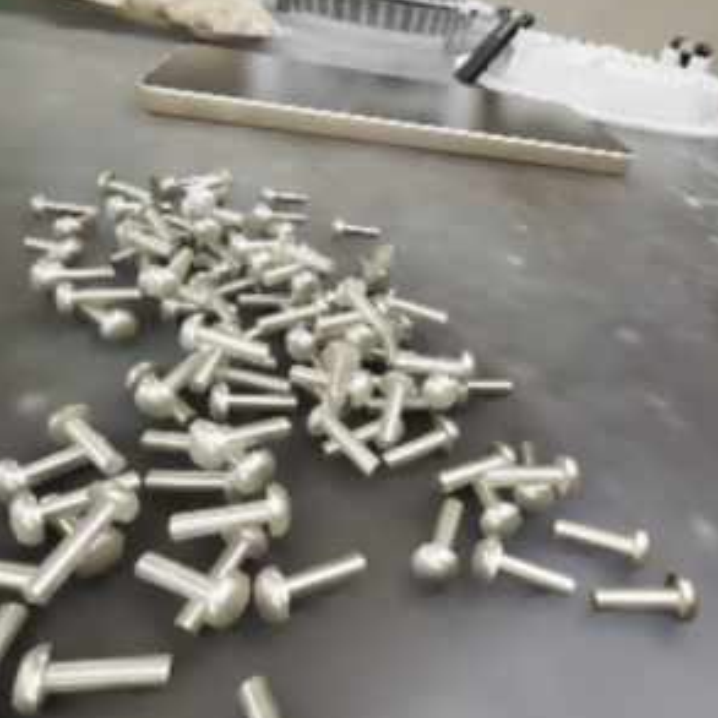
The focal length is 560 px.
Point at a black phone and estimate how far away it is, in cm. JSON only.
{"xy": [510, 138], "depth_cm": 19.2}
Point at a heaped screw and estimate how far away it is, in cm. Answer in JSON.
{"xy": [64, 675], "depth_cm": 4.4}
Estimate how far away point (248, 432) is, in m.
0.060
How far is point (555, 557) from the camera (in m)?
0.066
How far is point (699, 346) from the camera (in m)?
0.113
